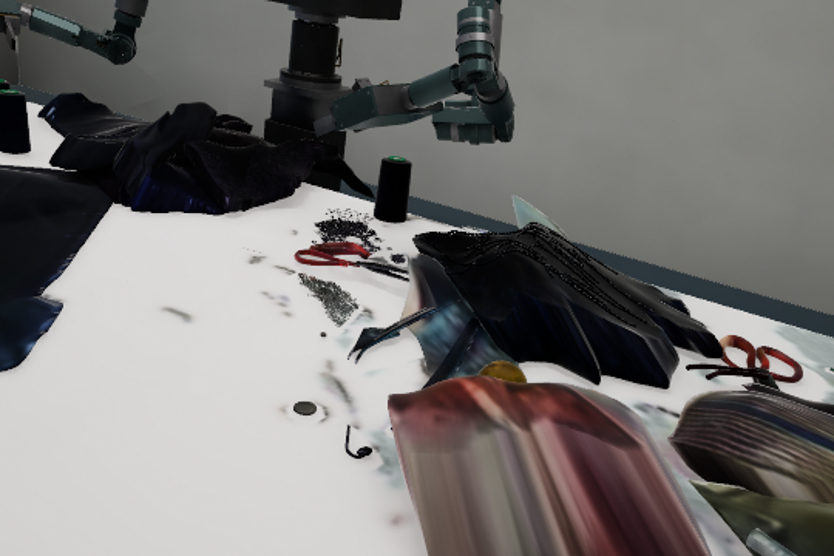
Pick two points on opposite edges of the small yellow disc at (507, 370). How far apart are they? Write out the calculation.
Actual span: about 4.1 cm
Opposite edges: (483, 366), (524, 374)
Span in pixels = sqrt((524 - 483)^2 + (374 - 366)^2) = 42 px
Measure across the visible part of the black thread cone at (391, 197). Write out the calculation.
Actual span: about 11.4 cm
Opposite edges: (389, 222), (395, 156)
Span in pixels = sqrt((395 - 389)^2 + (222 - 156)^2) = 66 px
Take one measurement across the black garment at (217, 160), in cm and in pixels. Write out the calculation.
Actual span: about 54.5 cm
Opposite edges: (57, 148), (351, 171)
Span in pixels = sqrt((351 - 57)^2 + (171 - 148)^2) = 295 px
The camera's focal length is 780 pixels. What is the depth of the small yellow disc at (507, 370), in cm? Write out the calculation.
Distance from the camera = focal length * actual span / span in pixels = 780 * 4.1 / 42 = 76.1 cm
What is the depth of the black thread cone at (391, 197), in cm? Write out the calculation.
Distance from the camera = focal length * actual span / span in pixels = 780 * 11.4 / 66 = 134.7 cm
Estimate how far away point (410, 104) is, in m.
1.120
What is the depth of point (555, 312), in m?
0.930
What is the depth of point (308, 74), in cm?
164.9
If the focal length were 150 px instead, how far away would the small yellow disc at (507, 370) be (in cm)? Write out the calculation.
Distance from the camera = focal length * actual span / span in pixels = 150 * 4.1 / 42 = 14.6 cm
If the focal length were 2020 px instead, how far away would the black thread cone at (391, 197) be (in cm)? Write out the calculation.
Distance from the camera = focal length * actual span / span in pixels = 2020 * 11.4 / 66 = 348.9 cm
